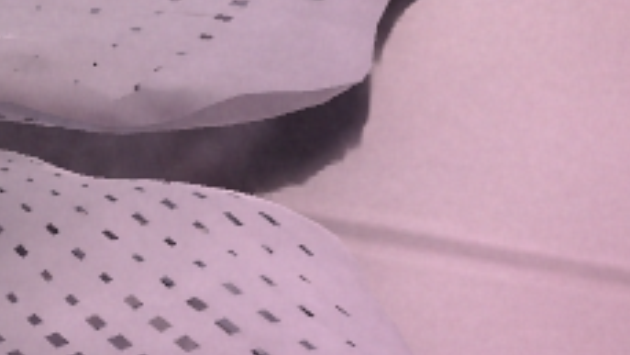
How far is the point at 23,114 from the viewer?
50.43 inches

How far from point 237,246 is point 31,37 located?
0.100 meters

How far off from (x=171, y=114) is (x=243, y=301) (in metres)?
0.097

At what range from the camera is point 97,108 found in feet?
4.206

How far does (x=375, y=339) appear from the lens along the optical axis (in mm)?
1210

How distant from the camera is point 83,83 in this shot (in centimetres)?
128.3

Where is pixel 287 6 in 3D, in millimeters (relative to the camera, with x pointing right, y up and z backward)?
(-7, 43, -1338)

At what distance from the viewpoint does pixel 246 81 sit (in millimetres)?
1289

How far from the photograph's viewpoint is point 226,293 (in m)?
1.204

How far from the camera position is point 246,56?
4.270 ft

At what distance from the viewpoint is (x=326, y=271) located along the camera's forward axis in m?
1.234

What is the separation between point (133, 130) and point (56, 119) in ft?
0.065

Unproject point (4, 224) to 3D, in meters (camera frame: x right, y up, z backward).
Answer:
(-0.072, -0.011, -1.231)

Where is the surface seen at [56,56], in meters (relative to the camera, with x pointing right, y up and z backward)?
(-0.063, 0.029, -1.288)

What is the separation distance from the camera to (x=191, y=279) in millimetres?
1209
